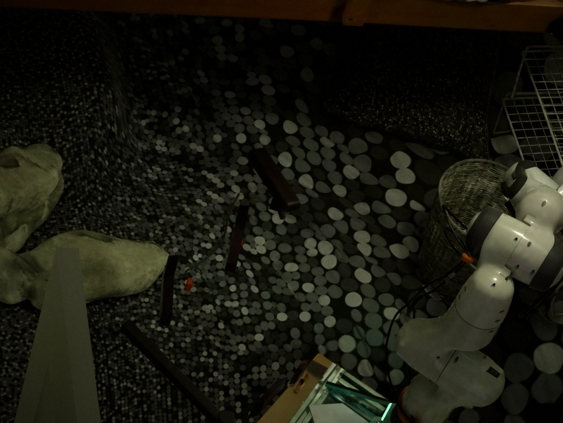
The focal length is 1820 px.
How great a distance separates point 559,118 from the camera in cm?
504.0

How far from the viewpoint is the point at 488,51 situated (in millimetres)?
5012

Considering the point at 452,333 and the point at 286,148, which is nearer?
the point at 452,333

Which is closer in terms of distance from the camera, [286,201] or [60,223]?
[286,201]

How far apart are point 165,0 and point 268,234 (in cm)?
78.3

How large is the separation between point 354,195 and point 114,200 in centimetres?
65.4

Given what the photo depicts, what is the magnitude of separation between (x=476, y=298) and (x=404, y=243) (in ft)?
3.069

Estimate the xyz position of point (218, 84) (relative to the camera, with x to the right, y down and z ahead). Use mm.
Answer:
(-168, -338, 4853)

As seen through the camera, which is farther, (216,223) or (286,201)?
(216,223)

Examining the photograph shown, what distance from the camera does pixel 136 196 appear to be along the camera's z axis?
4532 millimetres

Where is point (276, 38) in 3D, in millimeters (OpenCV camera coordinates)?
(-13, -475, 4992)

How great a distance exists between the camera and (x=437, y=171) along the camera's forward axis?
482.3cm

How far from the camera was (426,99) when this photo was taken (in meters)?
4.837

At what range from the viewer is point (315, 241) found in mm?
4572

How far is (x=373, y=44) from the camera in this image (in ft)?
16.040

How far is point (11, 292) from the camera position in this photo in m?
4.202

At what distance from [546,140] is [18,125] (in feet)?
4.778
